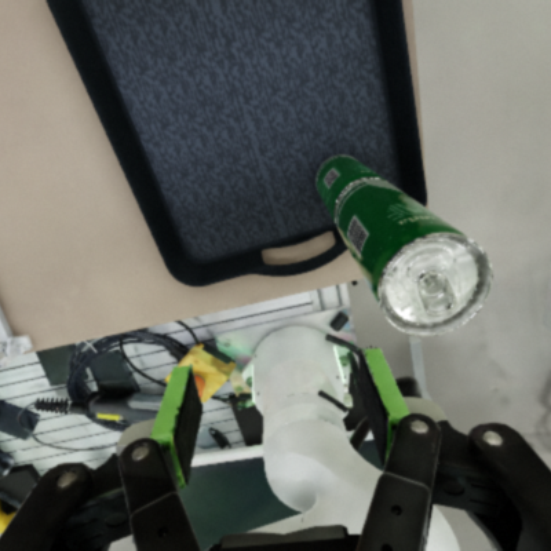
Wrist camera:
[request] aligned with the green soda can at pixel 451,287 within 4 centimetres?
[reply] No.
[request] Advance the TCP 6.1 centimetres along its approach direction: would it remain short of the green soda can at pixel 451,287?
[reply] No.
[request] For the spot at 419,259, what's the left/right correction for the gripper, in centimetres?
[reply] 6.4 centimetres right.
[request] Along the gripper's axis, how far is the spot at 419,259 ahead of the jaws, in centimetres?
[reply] Around 2.7 centimetres.
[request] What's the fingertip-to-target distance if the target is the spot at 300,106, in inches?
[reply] Around 12.0 inches.
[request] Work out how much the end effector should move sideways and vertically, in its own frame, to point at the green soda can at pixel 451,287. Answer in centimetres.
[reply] 8.0 centimetres right, 2.5 centimetres up.
